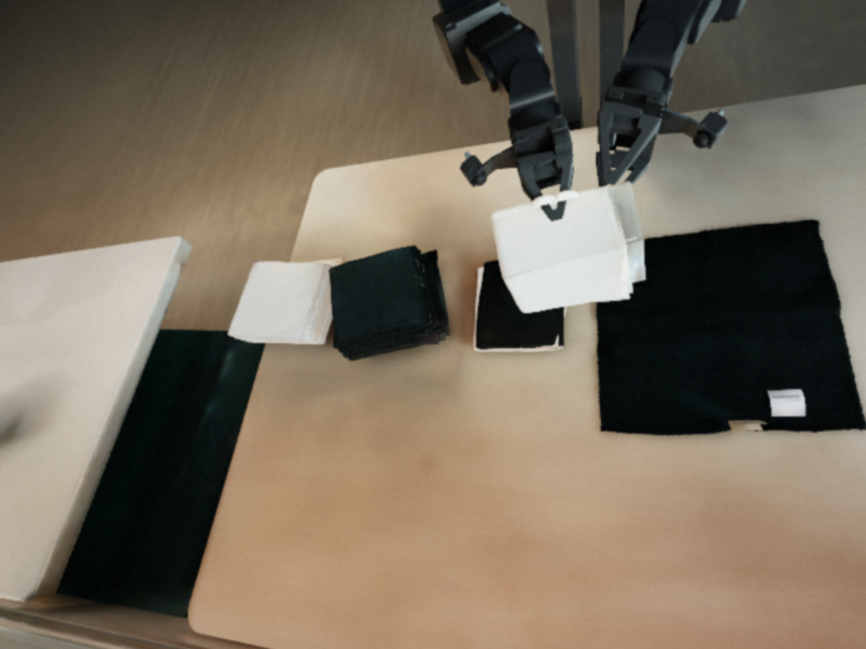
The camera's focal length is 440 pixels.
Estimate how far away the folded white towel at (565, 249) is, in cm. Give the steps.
Physical size ~ 17.2 cm
Opposite edges: (497, 259), (643, 238)
Apparent size = sqrt((643 - 497)**2 + (259 - 238)**2) = 148 px
Depth = focal length * physical size / apparent size = 440 * 17.2 / 148 = 51.1 cm
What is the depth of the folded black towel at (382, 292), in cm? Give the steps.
Physical size ~ 14.8 cm
Opposite edges: (331, 305), (421, 283)
Apparent size = sqrt((421 - 331)**2 + (305 - 283)**2) = 93 px
Depth = focal length * physical size / apparent size = 440 * 14.8 / 93 = 70.0 cm
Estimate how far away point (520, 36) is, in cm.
55.2
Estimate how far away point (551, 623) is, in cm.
54.2
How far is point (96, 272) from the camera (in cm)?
105.6
